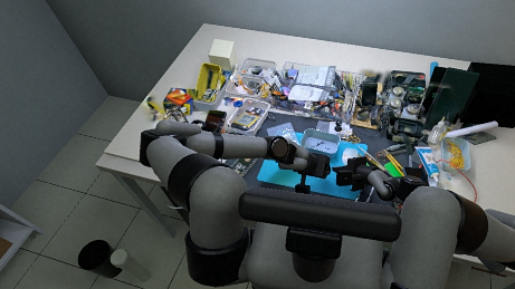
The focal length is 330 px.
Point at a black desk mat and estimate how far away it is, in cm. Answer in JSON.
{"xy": [373, 145], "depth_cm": 119.4}
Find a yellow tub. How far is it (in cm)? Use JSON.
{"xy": [206, 83], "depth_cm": 132.2}
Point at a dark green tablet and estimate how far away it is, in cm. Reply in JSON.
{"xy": [450, 96], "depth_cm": 115.5}
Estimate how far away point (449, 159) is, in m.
1.144
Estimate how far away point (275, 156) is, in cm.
82.4
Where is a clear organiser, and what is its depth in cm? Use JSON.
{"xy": [308, 106], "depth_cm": 122.9}
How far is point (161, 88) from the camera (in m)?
1.419
